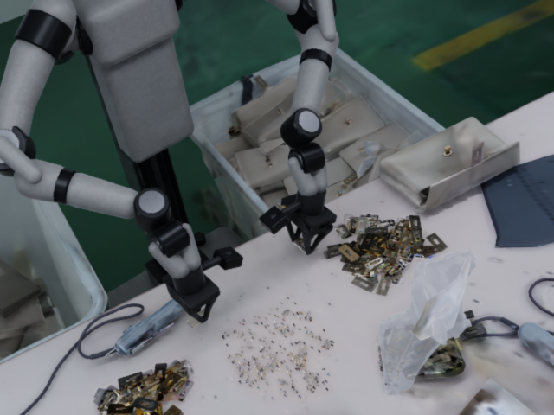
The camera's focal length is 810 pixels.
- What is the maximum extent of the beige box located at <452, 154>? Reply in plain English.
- About 0.8 feet.
